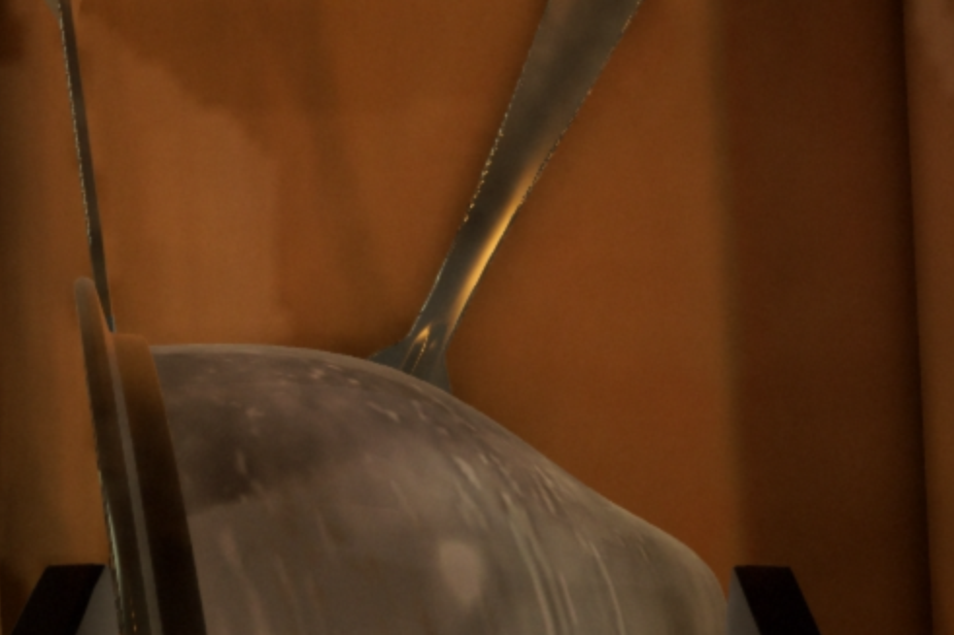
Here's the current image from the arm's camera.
Input: How far away along the pointing direction is the metal strainer at (x=576, y=45) from the gripper fingertips (metres)? Reply in plain English.
Output: Close to 0.095 metres.
Input: hmm, the metal strainer at (x=576, y=45)... left of my hand or right? Reply in plain English.
Output: Right!
